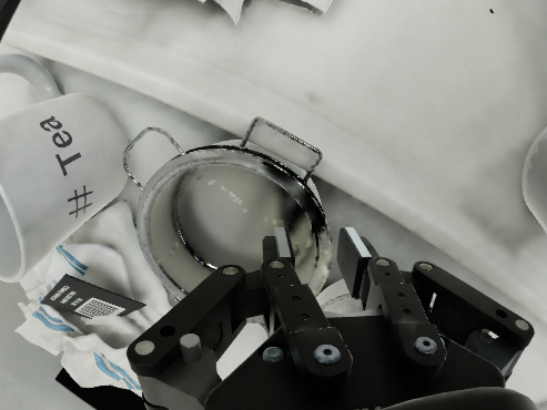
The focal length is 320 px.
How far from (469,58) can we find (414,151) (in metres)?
0.057

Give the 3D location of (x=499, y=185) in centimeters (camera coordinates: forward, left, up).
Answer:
(14.9, -12.5, 1.4)

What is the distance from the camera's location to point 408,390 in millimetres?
66

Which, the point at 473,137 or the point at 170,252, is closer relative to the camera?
the point at 473,137

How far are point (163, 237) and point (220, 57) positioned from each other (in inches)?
4.06

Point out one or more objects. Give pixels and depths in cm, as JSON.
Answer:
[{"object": "black tag", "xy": [90, 303], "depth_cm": 19.8}]

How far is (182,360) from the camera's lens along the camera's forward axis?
0.080 m

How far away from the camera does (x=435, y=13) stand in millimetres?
121

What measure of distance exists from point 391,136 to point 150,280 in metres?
0.187

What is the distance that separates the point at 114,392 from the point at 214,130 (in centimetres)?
54.3

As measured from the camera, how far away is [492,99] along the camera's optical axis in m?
0.131

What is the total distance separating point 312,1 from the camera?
123 mm

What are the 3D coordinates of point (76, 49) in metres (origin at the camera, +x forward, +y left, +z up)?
(0.132, 0.100, 0.084)

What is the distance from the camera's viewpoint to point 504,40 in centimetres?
11.7

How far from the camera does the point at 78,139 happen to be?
0.144 m

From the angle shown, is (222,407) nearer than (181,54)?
Yes

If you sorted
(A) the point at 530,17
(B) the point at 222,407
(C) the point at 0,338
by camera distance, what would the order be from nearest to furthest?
(B) the point at 222,407 < (A) the point at 530,17 < (C) the point at 0,338

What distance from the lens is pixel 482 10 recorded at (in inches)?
4.47
